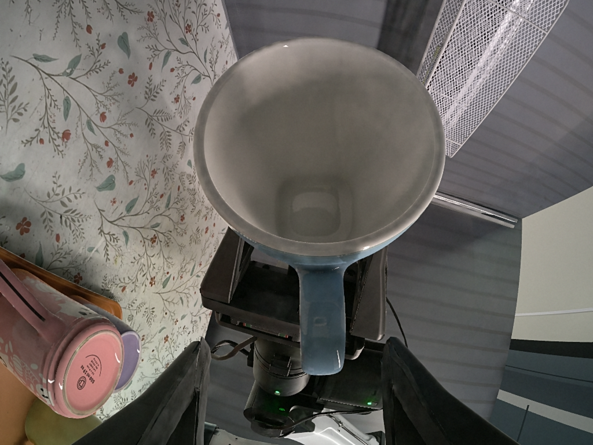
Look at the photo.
1. Depth to the blue mug seen at <336, 122>, please. In millimeters, please. Leave out the unit.
146
2. closer one? the spot at pixel <368, 77> / the pink mug seen at <90, 357>
spot at pixel <368, 77>
3. What is the direct line distance between the white mesh basket seen at <438, 59> and the spot at pixel <460, 260>? In millimeters, please. Leave out the unit.
696
4. Is the spot at pixel <88, 101> or the white mesh basket seen at <438, 59> the nearer one?
spot at pixel <88, 101>
5. please estimate depth for the spot at pixel <490, 347>
In millimeters, please. Leave out the unit.
744
6. How much distance separates the camera from the spot at pixel <439, 371>? In millimeters, please. Leave out the unit.
748
7. quick q: the spot at pixel <460, 260> farther from cam than the spot at pixel <439, 167>? (yes/no)
Yes
8. What's the camera depth reading for the spot at pixel <189, 292>? In millimeters, please. Leave out the unit.
620
